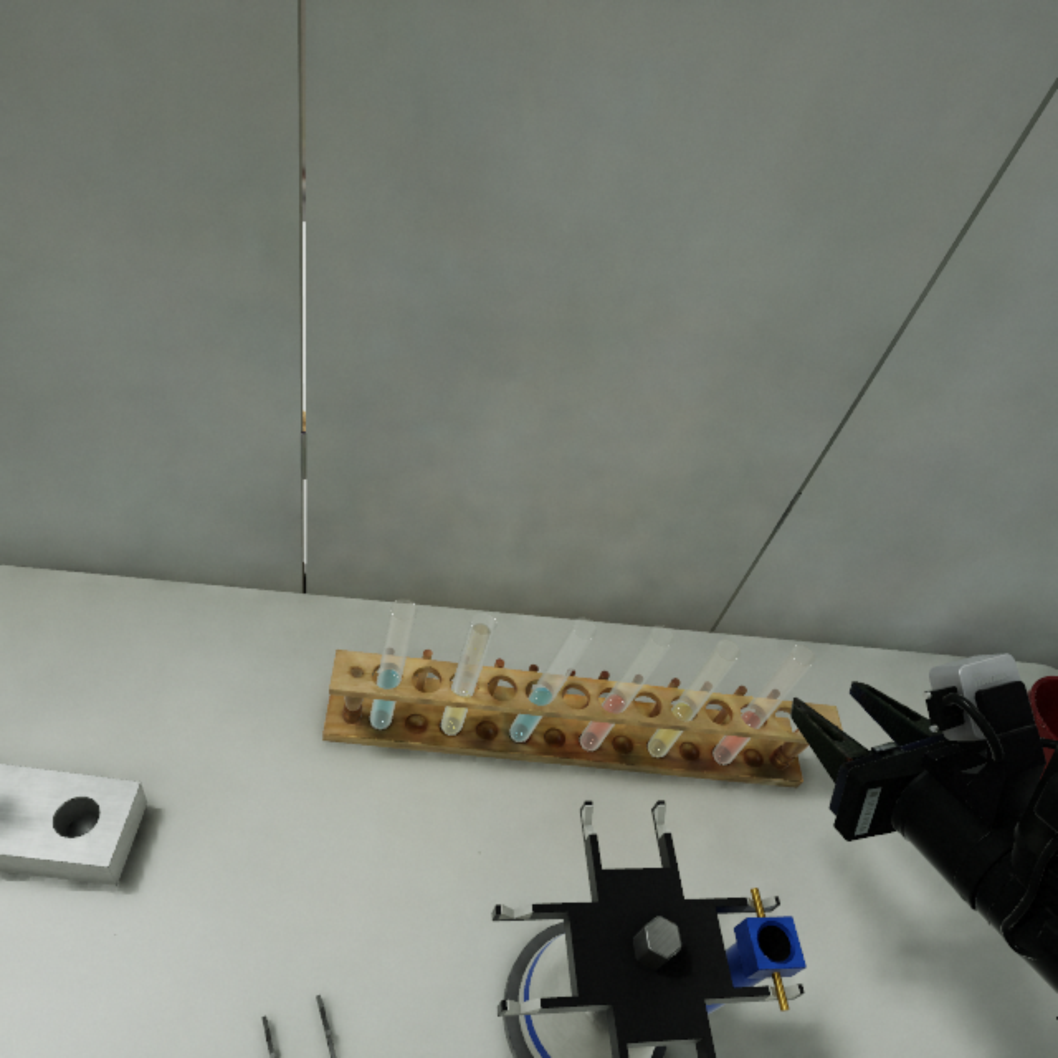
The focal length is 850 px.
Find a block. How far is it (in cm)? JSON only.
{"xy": [88, 810], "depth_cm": 59.8}
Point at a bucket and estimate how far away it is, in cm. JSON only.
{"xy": [756, 943], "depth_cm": 48.5}
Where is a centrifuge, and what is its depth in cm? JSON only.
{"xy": [597, 999], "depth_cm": 45.4}
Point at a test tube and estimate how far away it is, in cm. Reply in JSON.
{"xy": [581, 629], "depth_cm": 58.9}
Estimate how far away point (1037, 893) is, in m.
0.414
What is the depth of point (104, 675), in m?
0.681
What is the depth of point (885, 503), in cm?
70.7
